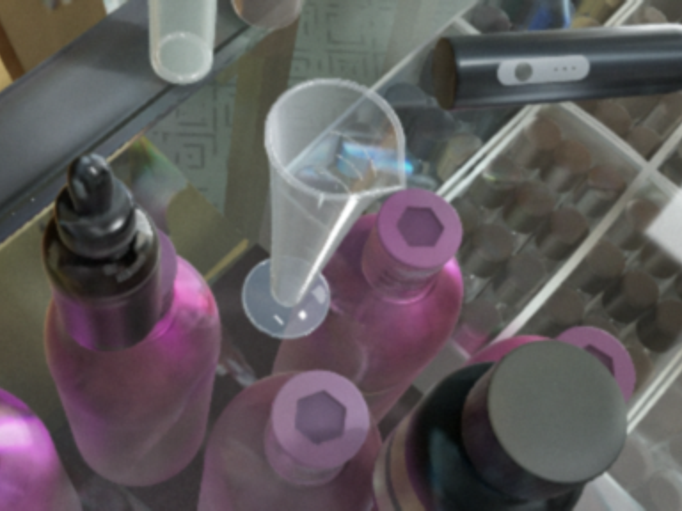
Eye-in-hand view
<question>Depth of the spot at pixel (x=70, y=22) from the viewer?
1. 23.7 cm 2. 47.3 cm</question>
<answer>2</answer>
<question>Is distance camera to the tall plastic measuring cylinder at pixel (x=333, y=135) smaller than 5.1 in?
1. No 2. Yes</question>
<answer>1</answer>
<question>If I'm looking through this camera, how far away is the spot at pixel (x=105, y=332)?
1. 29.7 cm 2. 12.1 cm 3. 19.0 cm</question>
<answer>1</answer>
